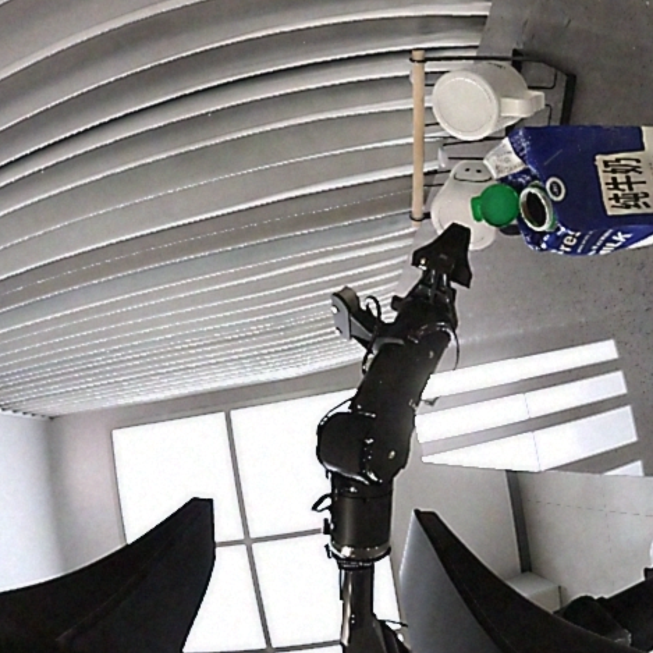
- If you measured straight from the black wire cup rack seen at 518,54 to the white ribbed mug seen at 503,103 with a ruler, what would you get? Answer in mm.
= 200
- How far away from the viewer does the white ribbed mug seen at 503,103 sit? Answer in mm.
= 380
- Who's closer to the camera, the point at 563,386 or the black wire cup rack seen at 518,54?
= black wire cup rack seen at 518,54
